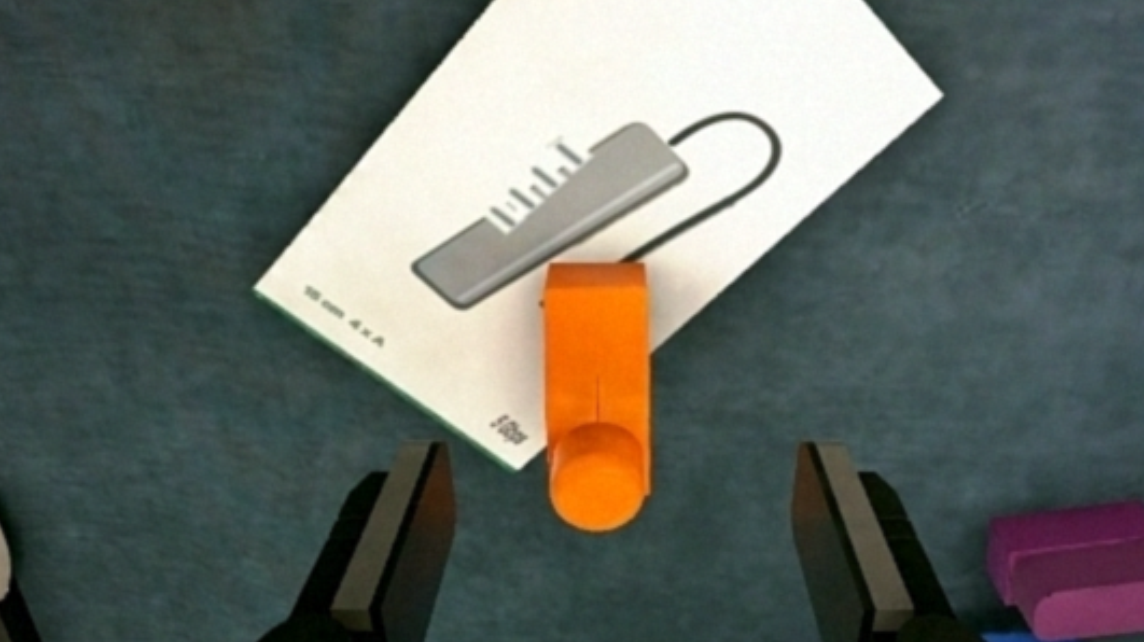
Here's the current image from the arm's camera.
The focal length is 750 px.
Q: what depth is the white box @ (x=640, y=106) at
Tell me briefly.
A: Maybe 218 millimetres.
Q: what depth is the orange toy @ (x=591, y=453) at
Tell me briefly.
A: Maybe 209 millimetres.
Q: How long is the orange toy @ (x=591, y=453) from one end to the other? Tell me briefly.
A: around 79 millimetres
Q: How wide should I open the fingers to get around the orange toy @ (x=591, y=453)? Tell me briefly.
A: Looks like 31 millimetres.
Q: Estimate the real-world distance between the white box @ (x=640, y=106) and the orange toy @ (x=591, y=453). Tell me briefly.
A: roughly 100 millimetres
